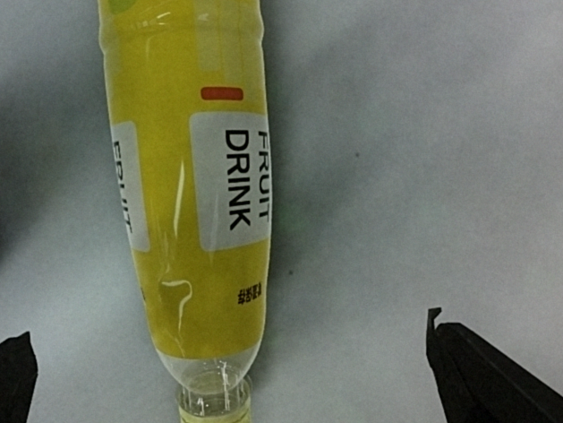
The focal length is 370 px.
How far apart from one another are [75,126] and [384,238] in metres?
0.165

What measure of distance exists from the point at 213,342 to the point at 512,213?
160 millimetres

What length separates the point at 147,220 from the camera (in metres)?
0.125

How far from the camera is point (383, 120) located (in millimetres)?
191

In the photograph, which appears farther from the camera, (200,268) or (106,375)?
(106,375)

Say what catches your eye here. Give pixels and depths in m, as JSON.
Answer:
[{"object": "yellow bottle", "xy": [178, 113], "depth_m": 0.115}]

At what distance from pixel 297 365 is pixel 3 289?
152 millimetres

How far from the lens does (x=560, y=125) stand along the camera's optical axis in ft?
0.670

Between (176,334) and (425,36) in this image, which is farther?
(425,36)

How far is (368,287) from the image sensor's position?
0.198 m

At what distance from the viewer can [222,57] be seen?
11.6 centimetres

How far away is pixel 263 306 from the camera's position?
15.5 centimetres

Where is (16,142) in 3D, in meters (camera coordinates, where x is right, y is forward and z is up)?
(-0.135, 0.165, 0.035)

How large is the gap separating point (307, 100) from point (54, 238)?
146 millimetres

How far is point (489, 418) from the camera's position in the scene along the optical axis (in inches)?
3.79

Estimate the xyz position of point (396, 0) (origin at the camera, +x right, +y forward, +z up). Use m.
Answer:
(0.057, 0.187, 0.108)

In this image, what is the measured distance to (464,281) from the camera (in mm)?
204
